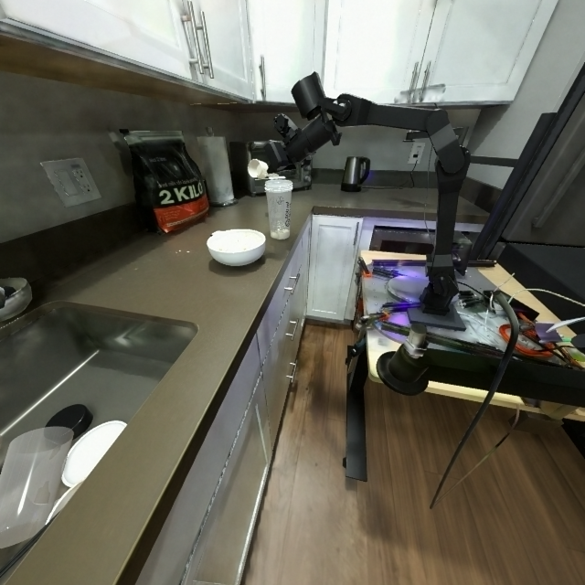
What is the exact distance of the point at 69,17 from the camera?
347 mm

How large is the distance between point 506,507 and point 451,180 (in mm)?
1329

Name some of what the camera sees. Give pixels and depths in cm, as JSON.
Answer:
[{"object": "white plastic scoop", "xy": [257, 169], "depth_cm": 68.8}, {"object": "sink cabinet door", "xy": [236, 518], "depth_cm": 56.7}, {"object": "paper towel roll", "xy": [221, 182], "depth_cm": 110.4}, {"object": "white bowl", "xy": [234, 256], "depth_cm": 57.2}]

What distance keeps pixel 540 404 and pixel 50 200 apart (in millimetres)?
1280

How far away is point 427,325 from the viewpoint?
61.3cm

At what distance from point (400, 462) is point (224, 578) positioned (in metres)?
0.839

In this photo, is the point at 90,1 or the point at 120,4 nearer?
the point at 90,1

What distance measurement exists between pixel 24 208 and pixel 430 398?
185.2cm

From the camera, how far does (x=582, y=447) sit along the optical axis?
957 mm

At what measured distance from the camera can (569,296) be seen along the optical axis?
24.59 inches

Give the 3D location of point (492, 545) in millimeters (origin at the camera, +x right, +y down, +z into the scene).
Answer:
(749, 948, 820)

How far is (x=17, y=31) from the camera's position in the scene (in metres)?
0.311

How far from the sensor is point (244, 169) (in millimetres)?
1282

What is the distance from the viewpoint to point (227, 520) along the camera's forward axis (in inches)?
19.67

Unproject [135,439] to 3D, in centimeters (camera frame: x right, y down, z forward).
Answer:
(-20.1, 18.8, 28.0)

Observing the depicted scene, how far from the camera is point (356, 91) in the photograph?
1.123 m

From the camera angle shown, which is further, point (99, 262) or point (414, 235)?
point (414, 235)

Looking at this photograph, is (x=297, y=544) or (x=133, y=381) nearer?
(x=133, y=381)
